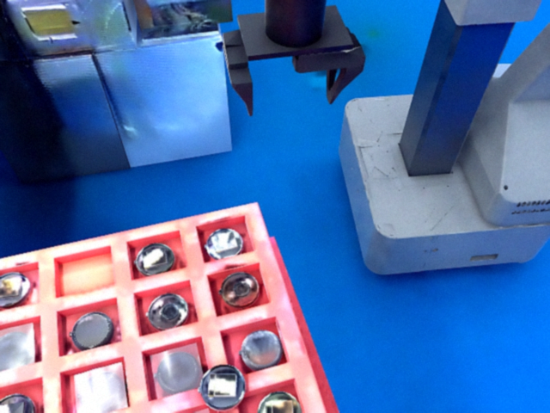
dist the surface at x=27, y=46 to the white square block @ x=101, y=385?
A) 43 in
B) 22 in
C) 11 in
D) 6 in
A)
The surface at x=377, y=196 — depth?
A) 36 in
B) 129 in
C) 84 in
D) 55 in
D)
distance camera the white square block @ x=101, y=385
A) 21 in
B) 42 in
A)
How far away does the surface at x=76, y=305 sit from the point where this was shot?
A) 8 in
B) 12 in
C) 16 in
D) 23 in
D)
Let me know the depth of the surface at x=521, y=194.
A) 50 in
B) 34 in
A)
How far are the watch movement @ x=218, y=383 and the surface at x=367, y=173 from each other?
A) 5 in
B) 39 in
C) 19 in
D) 10 in
B)
At what distance from the camera does the watch movement @ x=218, y=383 appear?
A) 8 in
B) 21 in
C) 5 in
D) 13 in
B)
